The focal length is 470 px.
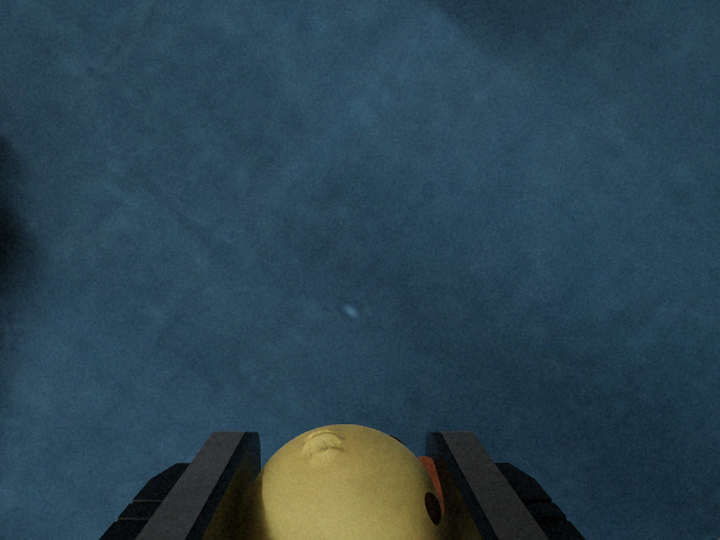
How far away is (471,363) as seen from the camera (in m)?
0.228

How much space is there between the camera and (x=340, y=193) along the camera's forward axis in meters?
0.216

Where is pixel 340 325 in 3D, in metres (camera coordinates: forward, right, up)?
(0.224, -0.009, -0.026)

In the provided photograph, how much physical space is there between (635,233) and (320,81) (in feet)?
0.519

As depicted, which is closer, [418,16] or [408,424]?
[418,16]

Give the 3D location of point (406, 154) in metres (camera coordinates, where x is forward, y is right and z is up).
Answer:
(0.214, 0.021, 0.051)

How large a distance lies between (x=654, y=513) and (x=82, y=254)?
1.015 ft

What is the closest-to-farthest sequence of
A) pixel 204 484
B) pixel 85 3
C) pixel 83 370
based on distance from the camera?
pixel 204 484
pixel 85 3
pixel 83 370

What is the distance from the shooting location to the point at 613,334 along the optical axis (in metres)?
0.227

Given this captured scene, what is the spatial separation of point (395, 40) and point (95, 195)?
0.495ft

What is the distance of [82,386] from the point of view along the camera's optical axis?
225mm

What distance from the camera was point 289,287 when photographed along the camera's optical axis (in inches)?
8.70

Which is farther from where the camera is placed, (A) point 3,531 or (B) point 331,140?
(A) point 3,531

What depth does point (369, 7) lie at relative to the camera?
0.206 m

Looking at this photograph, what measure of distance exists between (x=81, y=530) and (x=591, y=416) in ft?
0.872

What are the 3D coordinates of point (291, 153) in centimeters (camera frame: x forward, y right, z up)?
(21.3, -3.1, 5.2)

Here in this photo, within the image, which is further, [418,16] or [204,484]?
[418,16]

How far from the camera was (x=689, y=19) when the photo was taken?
21.0 cm

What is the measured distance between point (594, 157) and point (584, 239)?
0.121 feet

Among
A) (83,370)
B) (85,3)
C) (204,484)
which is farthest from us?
(83,370)

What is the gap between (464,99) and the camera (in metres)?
0.212

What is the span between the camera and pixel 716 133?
21.6 cm
